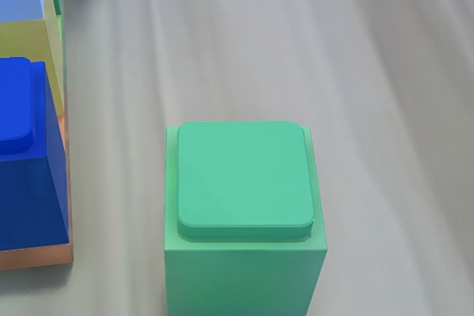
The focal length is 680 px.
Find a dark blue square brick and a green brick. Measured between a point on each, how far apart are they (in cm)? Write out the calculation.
Dark blue square brick: pixel (5, 126), depth ~ 15.5 cm
Green brick: pixel (243, 247), depth ~ 13.1 cm
Offset across the image ~ 5.8 cm
Depth offset = 15.5 - 13.1 = 2.4 cm
Total distance = sqrt(offset across the image**2 + depth offset**2) = sqrt(5.8**2 + 2.4**2) = 6.3 cm
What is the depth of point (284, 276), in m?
0.140
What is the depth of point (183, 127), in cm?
14.3
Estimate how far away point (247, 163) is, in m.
0.137
